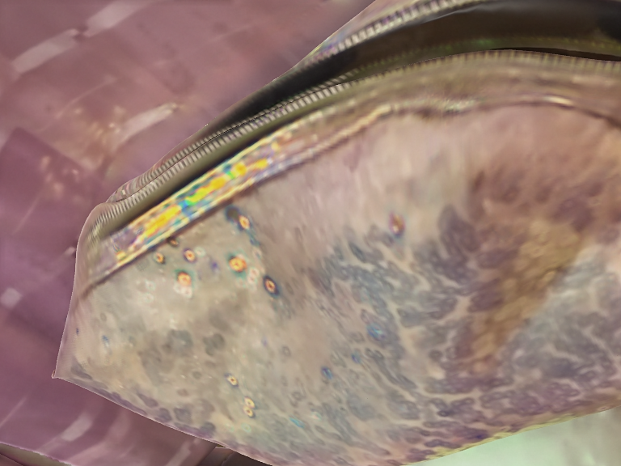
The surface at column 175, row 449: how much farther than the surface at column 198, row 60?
11.3 centimeters

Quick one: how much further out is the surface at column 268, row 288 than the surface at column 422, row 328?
4.6 centimeters

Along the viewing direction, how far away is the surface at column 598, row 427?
31.5 centimeters

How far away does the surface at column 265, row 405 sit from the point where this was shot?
31.5 centimeters

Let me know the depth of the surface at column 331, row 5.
29.5 centimeters

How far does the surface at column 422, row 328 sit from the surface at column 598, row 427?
8.8 centimeters

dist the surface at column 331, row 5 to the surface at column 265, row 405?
10.9 centimeters

